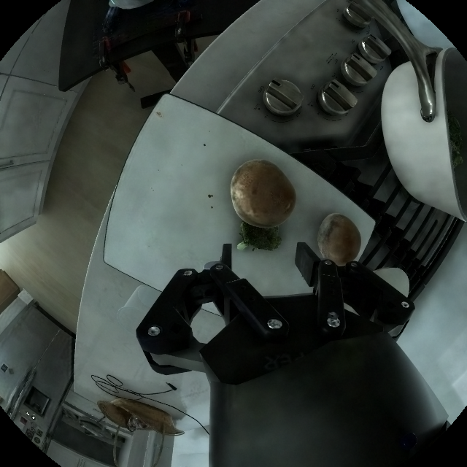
How far does the hob grate at 337,152 sit from the gripper fingertips?
Answer:
0.139m
Along the approach axis only, how far from the fingertips to the point at 228,179?
Answer:
0.043m
Determine the vertical component, in the gripper camera image, of the point at 360,220's offset from the gripper's pointing line.
Answer:
0.016m up
How much does the wrist need to advance for the fingertips to be even with the point at 360,220?
Answer:
0.043m
image from the wrist: is it up or down to get on the point at 228,179
Answer:
up
